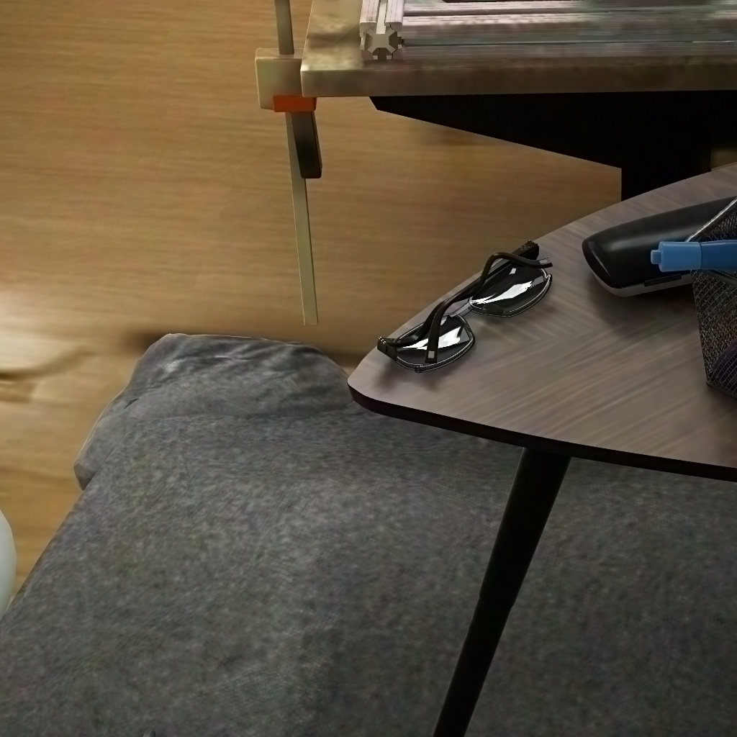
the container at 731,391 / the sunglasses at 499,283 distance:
0.18 meters.
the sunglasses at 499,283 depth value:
1.60 meters.
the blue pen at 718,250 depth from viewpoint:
1.41 meters.
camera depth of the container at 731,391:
1.50 meters.
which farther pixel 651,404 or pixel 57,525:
Pixel 57,525.
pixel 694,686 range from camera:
1.93 meters.
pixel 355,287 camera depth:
3.18 meters.
